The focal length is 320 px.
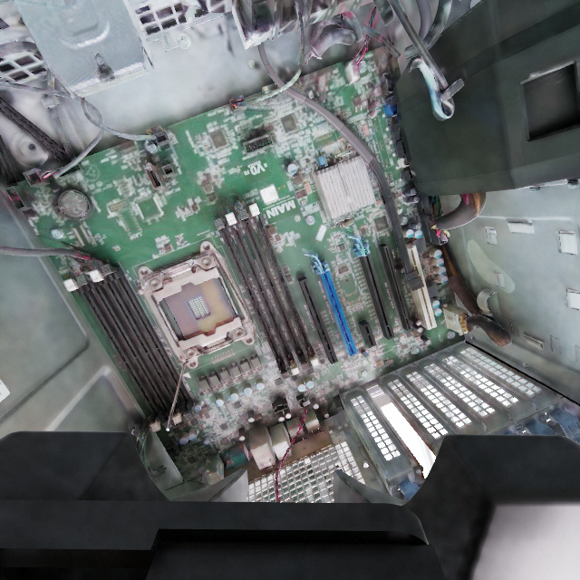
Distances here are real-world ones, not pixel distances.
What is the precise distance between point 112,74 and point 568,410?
1.204ft

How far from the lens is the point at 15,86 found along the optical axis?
0.705ft

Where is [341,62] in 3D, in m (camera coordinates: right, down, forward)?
(0.041, -0.185, 0.259)

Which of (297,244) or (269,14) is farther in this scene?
(297,244)

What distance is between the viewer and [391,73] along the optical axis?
0.258 m

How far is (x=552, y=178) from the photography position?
0.170m

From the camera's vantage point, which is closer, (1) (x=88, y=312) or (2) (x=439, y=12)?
(2) (x=439, y=12)

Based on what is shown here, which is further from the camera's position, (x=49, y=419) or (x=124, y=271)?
(x=124, y=271)

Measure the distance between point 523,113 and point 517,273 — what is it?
0.392ft

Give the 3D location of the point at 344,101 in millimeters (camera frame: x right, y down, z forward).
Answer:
(46, -157, 266)

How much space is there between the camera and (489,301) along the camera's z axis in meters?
0.284

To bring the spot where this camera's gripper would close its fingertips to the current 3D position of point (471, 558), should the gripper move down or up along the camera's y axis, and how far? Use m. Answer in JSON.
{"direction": "up", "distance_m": 0.049}

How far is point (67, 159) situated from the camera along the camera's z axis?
253 mm

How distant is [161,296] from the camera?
27.2 centimetres

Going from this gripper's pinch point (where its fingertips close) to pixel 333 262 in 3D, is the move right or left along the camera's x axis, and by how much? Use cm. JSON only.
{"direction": "right", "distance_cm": 4.0}

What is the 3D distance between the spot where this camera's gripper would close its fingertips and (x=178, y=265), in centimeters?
19.1

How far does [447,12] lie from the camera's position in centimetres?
18.3

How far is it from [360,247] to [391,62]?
6.04 inches

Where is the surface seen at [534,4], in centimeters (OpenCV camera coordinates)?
(11.4, -13.3, 15.0)

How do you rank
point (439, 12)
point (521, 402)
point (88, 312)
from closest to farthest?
point (439, 12) < point (521, 402) < point (88, 312)

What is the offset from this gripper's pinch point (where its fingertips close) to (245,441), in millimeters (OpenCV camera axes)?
(-46, 70, 182)

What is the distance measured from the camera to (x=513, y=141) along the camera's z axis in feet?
0.565

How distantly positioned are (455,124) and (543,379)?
0.209 m

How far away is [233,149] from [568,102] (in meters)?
0.212

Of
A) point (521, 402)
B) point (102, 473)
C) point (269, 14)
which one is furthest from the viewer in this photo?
point (521, 402)

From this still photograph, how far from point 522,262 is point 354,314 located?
0.140 metres

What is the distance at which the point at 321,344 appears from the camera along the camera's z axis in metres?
0.314
